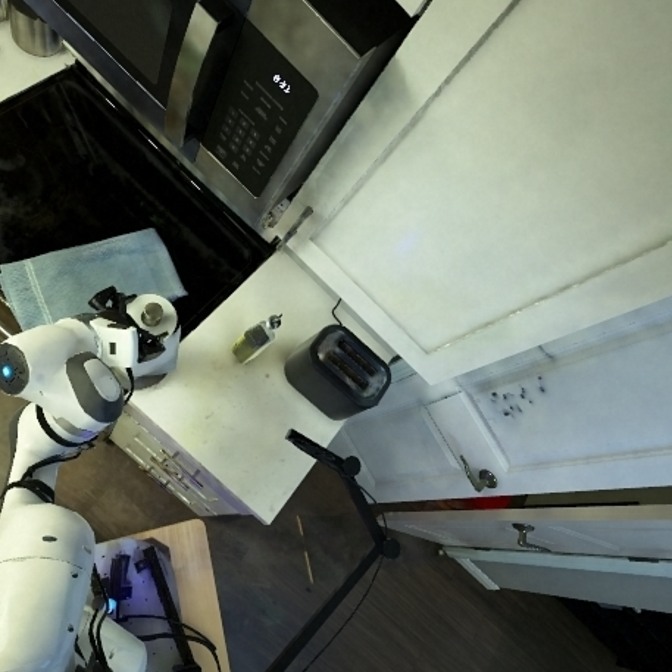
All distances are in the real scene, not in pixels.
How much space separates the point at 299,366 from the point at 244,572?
1.188 meters

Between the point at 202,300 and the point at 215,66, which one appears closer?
the point at 215,66

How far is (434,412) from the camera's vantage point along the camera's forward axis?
5.652ft

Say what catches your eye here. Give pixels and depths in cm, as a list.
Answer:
- olive oil bottle (249, 350): 135.3 cm
- door (580, 530): 153.9 cm
- black toaster (355, 368): 137.7 cm

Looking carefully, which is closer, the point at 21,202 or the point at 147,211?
the point at 21,202

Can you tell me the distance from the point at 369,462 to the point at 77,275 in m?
1.350

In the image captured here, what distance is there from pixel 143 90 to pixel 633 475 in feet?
4.242

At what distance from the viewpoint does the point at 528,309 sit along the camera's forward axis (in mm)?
821

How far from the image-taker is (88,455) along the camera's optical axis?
203.6 centimetres

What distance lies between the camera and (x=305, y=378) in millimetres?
1410

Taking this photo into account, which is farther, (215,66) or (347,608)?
(347,608)

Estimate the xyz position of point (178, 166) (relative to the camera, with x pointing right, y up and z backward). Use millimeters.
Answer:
(-449, 482, -1526)

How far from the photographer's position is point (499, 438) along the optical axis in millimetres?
1549

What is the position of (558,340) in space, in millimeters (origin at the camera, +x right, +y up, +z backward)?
(514, -11, -1255)

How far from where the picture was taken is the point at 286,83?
0.698 m

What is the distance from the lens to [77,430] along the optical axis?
753 millimetres

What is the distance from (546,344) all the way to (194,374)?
0.875 metres

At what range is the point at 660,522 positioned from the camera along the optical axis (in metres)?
1.244
